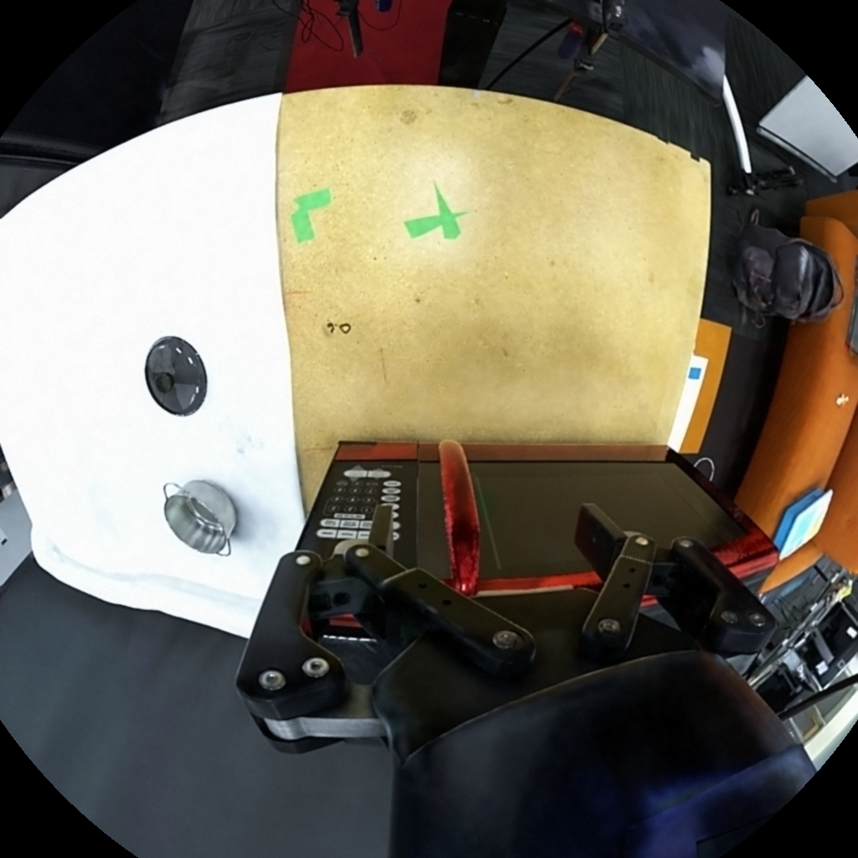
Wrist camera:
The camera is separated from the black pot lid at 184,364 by 40.4 cm.
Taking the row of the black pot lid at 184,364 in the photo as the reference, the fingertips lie below it.
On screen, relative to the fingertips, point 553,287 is higher.
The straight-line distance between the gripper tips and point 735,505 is 36.6 cm.
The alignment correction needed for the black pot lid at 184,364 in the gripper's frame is 35.5 cm to the left and 7.3 cm up.
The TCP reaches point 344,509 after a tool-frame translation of 10.2 cm to the left, 6.5 cm down and 13.9 cm forward.
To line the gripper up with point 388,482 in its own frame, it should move 6.5 cm to the left and 5.7 cm down.
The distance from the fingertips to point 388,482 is 20.5 cm.
